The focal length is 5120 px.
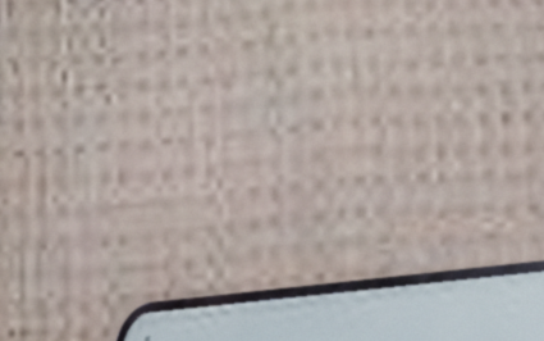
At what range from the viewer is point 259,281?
184.1 centimetres

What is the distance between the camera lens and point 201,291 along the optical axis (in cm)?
184.2

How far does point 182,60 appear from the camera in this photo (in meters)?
1.870

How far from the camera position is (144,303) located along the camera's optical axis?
72.53 inches

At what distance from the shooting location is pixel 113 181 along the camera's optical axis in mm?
1858

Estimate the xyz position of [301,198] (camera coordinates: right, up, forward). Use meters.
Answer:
(0.011, -0.010, 1.850)

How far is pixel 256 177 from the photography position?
185.3 cm

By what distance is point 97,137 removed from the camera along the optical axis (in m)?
1.863

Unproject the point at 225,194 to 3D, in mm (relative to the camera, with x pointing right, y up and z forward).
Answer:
(-17, -9, 1852)

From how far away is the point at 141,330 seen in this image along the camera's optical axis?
1.795 m

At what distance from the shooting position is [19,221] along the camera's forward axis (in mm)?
1856
